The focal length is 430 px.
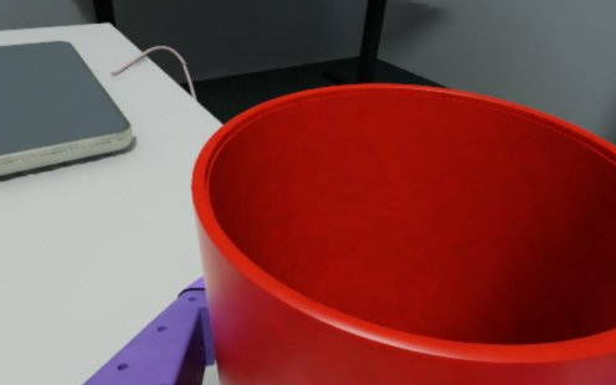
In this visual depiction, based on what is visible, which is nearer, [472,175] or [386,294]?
[472,175]

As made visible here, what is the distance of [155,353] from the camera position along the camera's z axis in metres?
0.070

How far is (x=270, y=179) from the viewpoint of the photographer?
0.090 metres

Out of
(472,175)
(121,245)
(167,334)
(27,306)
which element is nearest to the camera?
(167,334)

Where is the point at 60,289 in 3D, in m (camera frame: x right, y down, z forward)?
(-0.099, 0.039, 0.168)

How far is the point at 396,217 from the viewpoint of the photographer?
109mm

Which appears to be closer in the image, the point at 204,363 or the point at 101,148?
the point at 204,363

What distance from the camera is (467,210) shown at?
9.9 centimetres

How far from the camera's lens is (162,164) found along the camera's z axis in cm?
25.0

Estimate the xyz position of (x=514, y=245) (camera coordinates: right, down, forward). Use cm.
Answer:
(4.3, 1.1, 9.3)

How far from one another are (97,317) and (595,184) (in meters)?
0.161

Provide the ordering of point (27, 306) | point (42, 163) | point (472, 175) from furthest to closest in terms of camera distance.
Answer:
point (42, 163) > point (27, 306) > point (472, 175)

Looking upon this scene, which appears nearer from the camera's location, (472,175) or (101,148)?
(472,175)

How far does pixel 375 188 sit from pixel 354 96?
2.5 cm

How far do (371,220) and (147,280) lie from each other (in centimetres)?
11.0

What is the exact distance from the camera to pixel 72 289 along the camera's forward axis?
0.169 m

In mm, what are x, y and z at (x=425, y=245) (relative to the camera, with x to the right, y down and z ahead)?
(30, 13, 111)

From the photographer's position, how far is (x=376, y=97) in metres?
0.092

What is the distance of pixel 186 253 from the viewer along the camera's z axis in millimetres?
191

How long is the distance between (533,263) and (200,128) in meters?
0.244

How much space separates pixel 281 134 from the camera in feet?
0.285

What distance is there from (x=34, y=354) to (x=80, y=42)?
38.4 cm

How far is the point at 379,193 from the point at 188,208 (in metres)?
0.138
